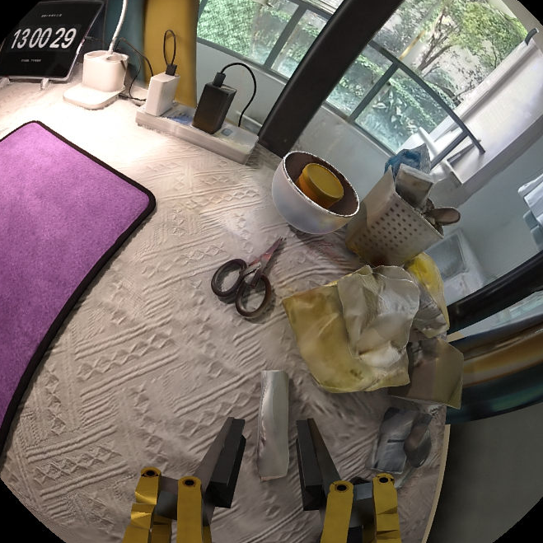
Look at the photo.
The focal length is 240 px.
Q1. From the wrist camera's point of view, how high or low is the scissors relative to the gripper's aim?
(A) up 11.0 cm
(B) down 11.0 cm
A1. (A)

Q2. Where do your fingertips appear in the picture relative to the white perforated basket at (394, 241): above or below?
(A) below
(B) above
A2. (A)

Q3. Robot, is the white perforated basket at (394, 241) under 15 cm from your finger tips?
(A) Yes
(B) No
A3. (B)

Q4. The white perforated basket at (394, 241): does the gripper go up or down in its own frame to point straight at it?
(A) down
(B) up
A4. (B)

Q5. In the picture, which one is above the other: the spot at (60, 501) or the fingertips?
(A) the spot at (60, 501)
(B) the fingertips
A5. (B)

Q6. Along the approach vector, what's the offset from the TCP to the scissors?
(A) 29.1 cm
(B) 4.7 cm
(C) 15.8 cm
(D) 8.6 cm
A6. (D)

